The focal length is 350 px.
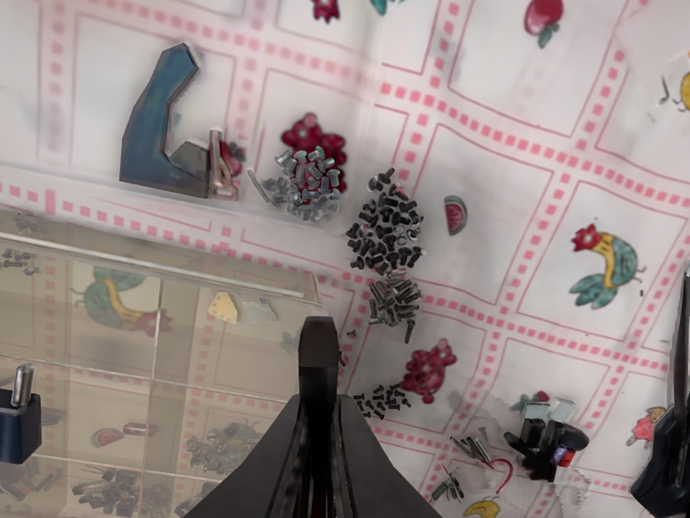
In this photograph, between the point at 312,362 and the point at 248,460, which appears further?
the point at 312,362

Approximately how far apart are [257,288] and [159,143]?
7.8 centimetres

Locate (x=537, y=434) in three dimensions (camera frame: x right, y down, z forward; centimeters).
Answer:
(10.6, 9.7, 19.5)

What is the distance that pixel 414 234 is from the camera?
159 mm

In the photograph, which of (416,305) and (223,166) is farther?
(416,305)

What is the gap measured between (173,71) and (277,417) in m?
0.135

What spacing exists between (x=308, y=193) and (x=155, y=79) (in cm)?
7.4

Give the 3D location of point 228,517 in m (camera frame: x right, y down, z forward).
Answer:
(-0.015, 0.034, 0.046)

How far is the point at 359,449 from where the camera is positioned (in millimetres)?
65

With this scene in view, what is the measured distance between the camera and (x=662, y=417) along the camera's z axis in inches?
7.91

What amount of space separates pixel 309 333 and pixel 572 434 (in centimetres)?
19.5

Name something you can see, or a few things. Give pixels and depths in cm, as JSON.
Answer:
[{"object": "black tweezers", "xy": [682, 345], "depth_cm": 18.2}, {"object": "small pale rectangular block", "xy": [542, 408], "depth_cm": 19.4}, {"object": "small pale square block", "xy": [563, 410], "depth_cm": 19.2}]

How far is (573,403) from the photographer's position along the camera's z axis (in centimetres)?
19.4

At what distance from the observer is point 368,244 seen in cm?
15.9

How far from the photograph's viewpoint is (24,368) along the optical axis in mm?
113

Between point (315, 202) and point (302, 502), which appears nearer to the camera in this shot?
point (302, 502)

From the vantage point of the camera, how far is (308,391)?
8.6cm

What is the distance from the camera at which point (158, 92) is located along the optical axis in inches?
5.54
